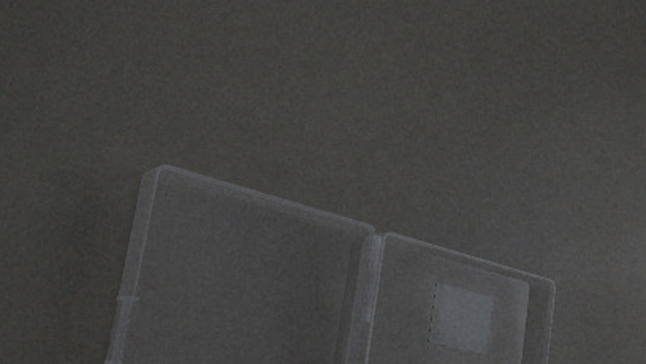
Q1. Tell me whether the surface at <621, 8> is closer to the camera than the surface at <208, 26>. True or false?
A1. false

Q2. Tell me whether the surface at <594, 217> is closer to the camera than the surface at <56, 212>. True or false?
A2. false

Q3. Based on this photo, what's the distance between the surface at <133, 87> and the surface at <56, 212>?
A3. 1.9 inches

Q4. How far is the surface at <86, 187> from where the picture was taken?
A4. 10.9 inches

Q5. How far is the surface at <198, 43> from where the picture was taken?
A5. 12.0 inches

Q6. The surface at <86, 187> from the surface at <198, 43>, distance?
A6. 2.5 inches

